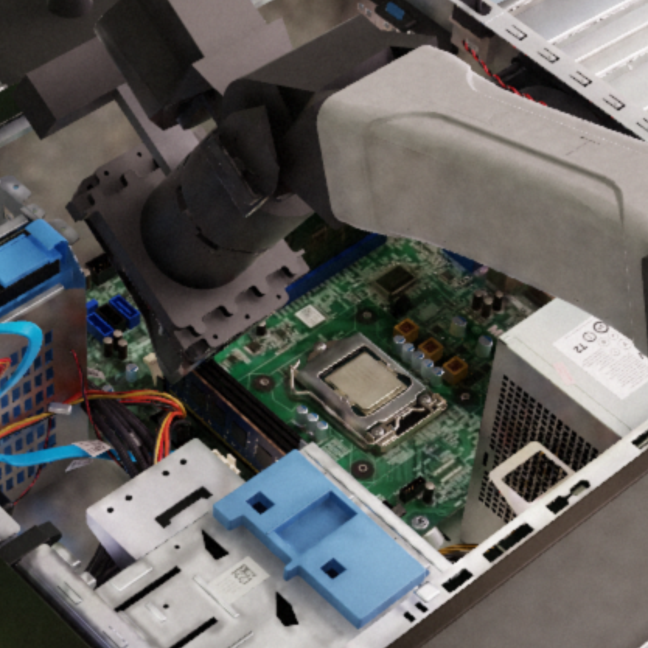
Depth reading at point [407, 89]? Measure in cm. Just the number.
84.0
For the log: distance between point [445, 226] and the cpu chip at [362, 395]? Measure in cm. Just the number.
31.7
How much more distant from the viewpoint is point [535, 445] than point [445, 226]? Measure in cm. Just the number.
12.9
